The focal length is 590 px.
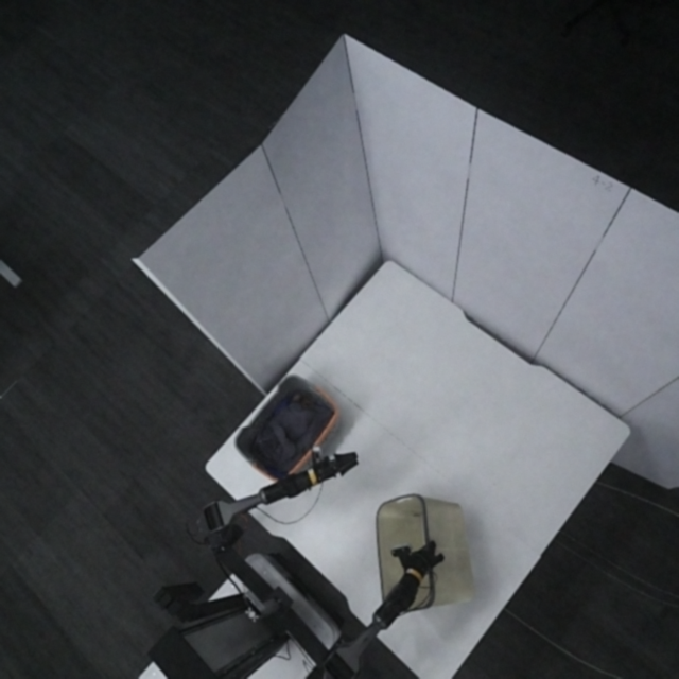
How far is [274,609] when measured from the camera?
197.7cm

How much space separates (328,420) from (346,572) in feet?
1.866

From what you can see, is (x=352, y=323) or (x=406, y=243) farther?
(x=352, y=323)

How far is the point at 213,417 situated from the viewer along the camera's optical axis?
3.258 meters

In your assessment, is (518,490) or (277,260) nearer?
(277,260)

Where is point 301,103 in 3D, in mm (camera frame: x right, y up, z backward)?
(-98, 617, -1541)

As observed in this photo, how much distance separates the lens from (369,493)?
2.284 meters

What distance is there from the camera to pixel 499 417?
2.319m

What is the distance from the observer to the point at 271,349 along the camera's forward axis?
2297 mm

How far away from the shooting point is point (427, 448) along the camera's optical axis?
231.5 cm

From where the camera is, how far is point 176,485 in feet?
10.352

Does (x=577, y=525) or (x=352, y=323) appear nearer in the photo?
(x=352, y=323)

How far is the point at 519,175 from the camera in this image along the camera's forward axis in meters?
1.521

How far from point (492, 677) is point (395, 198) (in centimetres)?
216.0

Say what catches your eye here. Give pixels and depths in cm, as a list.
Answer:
- dark towel (262, 449): 234.0 cm

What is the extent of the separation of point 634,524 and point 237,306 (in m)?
2.192

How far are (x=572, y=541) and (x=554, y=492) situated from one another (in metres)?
0.791

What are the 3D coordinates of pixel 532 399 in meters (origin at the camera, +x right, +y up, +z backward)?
(0.760, -0.237, -2.326)
